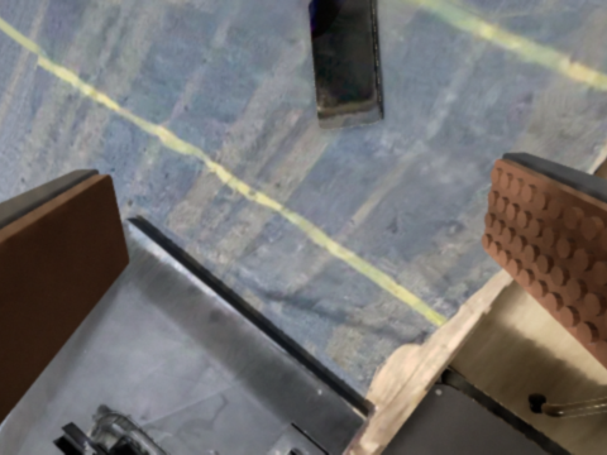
the smartphone at (342, 71) → the surface at (37, 325) length - 49.2 centimetres.
the smartphone at (342, 71) depth estimate - 49.7 centimetres.
range to the surface at (358, 142) - 51.0 centimetres.
the surface at (540, 190) distance to camera - 6.8 centimetres.
depth to the surface at (576, 210) - 5.9 centimetres.
the surface at (243, 75) depth from viewpoint - 53.9 centimetres.
